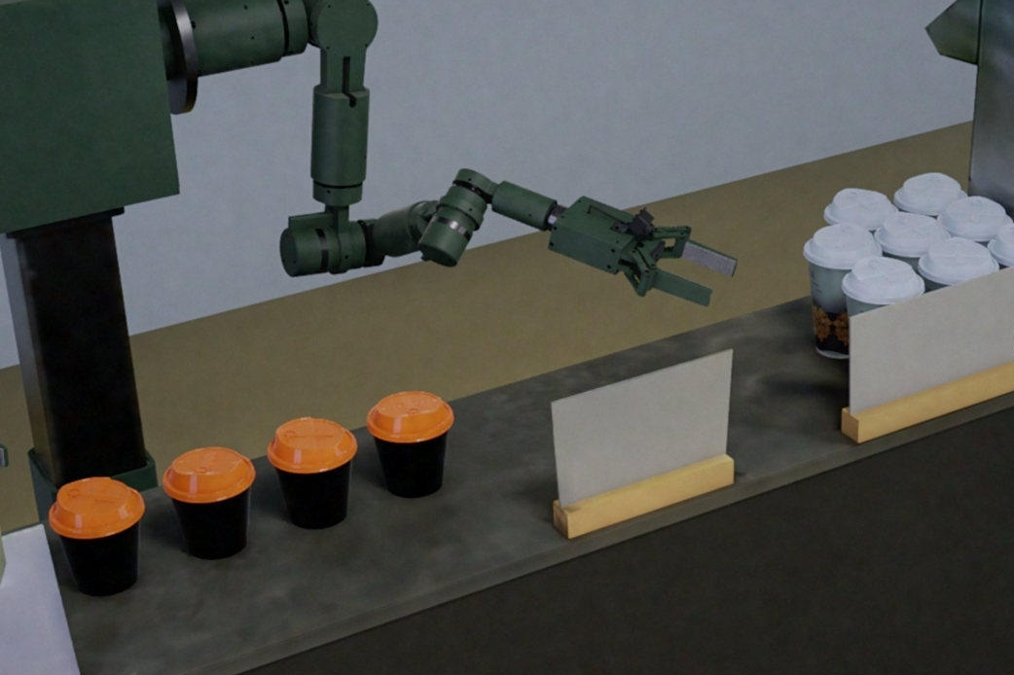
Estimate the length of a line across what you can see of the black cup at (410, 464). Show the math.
Real span ≈ 6.9 cm
Edge pixels: (381, 467), (445, 462)
Span in the image = sqrt((445 - 381)^2 + (467 - 462)^2) = 64 px
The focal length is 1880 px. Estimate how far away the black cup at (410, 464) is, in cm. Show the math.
Depth = focal length * real span / span in the image = 1880 * 6.9 / 64 = 202.7 cm
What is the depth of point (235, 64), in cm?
244.9
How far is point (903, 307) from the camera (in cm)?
209.6
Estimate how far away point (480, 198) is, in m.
2.356
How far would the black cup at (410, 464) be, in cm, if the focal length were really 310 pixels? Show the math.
Depth = focal length * real span / span in the image = 310 * 6.9 / 64 = 33.4 cm
